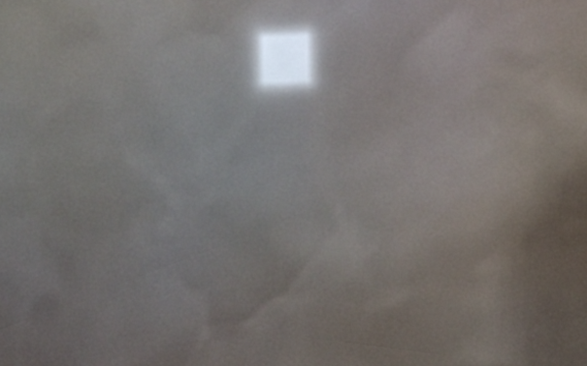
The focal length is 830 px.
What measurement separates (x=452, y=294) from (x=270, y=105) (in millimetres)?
43

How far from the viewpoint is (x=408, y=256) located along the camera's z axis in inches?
5.27

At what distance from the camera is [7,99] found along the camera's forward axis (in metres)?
0.146

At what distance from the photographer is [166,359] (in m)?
0.141

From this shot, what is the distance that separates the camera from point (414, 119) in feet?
0.437

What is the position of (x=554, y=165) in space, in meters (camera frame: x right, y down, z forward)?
(0.041, -0.003, 0.130)

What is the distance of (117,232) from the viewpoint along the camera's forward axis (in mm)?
142

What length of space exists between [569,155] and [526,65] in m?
0.016

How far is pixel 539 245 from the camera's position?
0.427 ft

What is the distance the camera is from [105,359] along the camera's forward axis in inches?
5.64

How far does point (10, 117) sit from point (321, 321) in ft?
0.213

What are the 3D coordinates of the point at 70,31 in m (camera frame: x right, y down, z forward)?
(-0.039, -0.026, 0.143)

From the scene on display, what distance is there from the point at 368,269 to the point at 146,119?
4.5 centimetres

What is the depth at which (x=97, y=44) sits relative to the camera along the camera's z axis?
14.3 cm

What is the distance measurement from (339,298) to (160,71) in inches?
1.92

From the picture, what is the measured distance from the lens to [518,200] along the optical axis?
131 mm

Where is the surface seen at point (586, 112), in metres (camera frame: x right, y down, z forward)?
(0.046, -0.011, 0.129)

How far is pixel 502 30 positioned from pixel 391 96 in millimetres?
20
